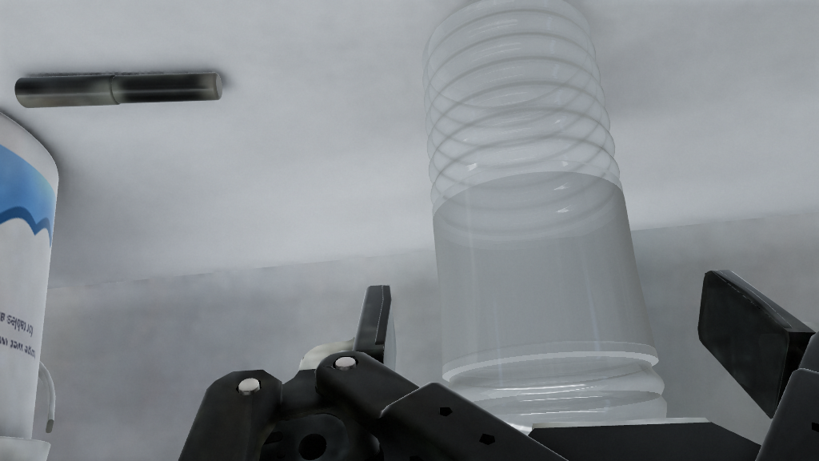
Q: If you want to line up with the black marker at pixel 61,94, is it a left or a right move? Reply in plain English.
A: Looks like left.
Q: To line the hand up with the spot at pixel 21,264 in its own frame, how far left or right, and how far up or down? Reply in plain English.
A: In the gripper frame, pointing the fingers straight at the spot at pixel 21,264 calls for a shift of 0.212 metres left and 0.025 metres down.
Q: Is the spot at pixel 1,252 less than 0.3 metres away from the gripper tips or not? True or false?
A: true
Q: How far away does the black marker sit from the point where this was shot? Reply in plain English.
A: 0.232 metres or so.
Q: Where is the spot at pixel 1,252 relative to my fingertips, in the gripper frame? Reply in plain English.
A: Go 0.213 metres left, 0.016 metres down and 0.065 metres forward.
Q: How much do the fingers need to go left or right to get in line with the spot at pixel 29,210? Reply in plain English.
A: Something like 0.216 metres left.
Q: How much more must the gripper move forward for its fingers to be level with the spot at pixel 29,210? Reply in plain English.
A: 0.092 metres in the pointing direction.
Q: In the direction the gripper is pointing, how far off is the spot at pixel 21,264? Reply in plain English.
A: I'd say 0.074 metres.
